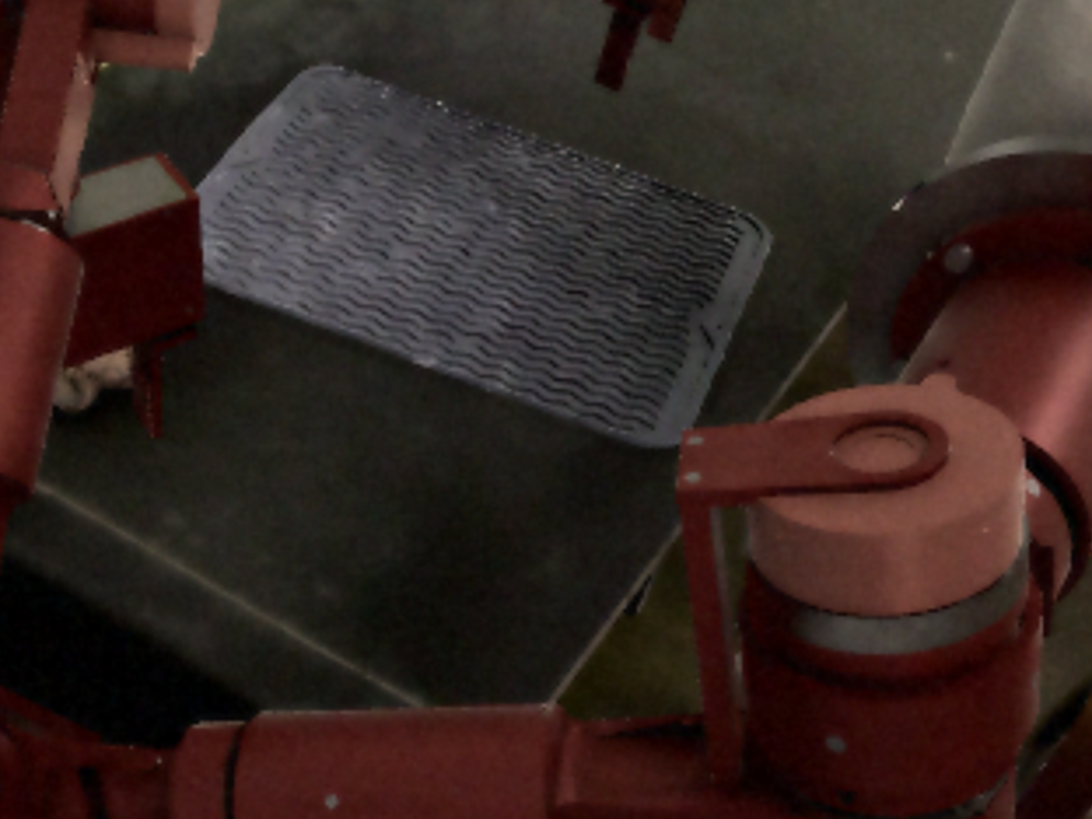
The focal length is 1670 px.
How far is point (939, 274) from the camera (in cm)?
68.4
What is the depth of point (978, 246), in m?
0.668
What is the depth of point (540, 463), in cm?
110.2
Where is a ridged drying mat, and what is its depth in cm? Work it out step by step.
Pixel: (488, 302)
Edge pixels: (220, 157), (727, 342)
Size in pixels = √((727 − 220)² + (342 − 157)²) = 540 px
True size ≈ 40.4 cm
Depth = focal length × true size / size in pixels = 1670 × 40.4 / 540 = 124.9 cm
